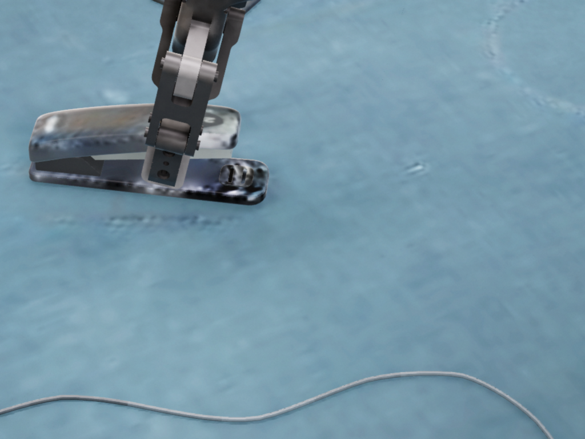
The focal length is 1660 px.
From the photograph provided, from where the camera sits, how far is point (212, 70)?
2.505ft

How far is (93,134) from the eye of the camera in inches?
34.35

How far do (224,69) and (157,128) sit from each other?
4.6 centimetres

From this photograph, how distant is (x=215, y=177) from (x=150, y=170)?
64mm

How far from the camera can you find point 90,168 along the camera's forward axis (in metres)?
0.886

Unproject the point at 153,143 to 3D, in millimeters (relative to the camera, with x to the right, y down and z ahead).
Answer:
(-67, -36, 799)

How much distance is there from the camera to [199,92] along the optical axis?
2.526 ft

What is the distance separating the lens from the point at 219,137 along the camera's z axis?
0.862 m

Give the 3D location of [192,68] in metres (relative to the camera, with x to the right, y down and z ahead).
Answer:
(-0.046, -0.069, 0.762)

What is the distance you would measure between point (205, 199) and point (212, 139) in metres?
0.040

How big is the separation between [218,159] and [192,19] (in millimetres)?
137

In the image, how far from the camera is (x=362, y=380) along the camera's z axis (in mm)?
802

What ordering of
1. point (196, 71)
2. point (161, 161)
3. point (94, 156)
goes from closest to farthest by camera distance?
point (196, 71)
point (161, 161)
point (94, 156)

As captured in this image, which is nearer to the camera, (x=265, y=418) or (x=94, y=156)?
(x=265, y=418)

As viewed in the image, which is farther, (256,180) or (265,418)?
(256,180)

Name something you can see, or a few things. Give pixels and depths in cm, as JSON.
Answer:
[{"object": "cable", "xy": [74, 398], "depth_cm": 78.9}]

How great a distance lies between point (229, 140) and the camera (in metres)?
0.864

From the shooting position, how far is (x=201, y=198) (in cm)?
88.7
